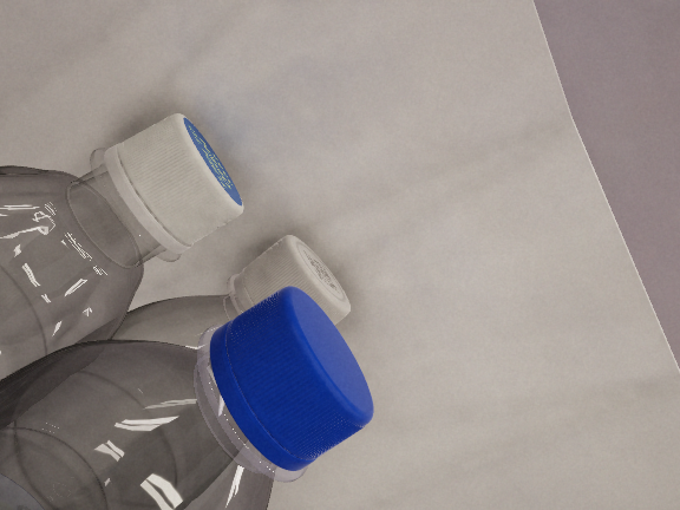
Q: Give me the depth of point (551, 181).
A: 14.7 centimetres
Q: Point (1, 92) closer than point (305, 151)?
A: yes
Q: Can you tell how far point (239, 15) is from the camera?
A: 11.9 centimetres
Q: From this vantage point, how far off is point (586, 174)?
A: 14.3 centimetres
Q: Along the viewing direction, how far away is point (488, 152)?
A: 15.0 centimetres
